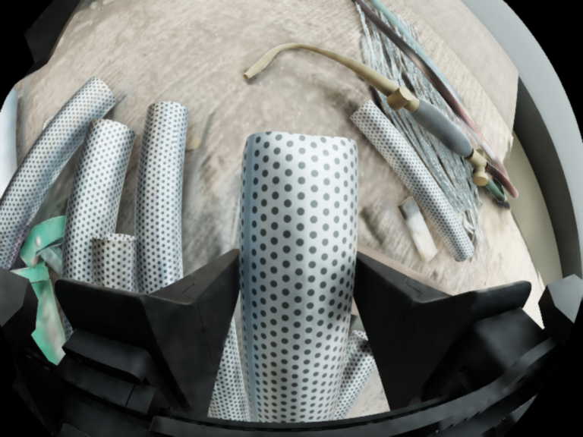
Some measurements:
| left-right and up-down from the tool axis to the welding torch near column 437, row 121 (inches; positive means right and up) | [+7.3, +3.4] |
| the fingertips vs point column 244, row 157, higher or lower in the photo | lower |
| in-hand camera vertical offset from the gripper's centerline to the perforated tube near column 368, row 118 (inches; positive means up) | +3.1 |
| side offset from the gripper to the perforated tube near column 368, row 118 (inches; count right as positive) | +3.4 |
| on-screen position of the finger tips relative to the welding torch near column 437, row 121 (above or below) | below |
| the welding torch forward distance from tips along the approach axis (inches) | 6.3 |
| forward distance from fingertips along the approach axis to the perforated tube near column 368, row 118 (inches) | 6.0 |
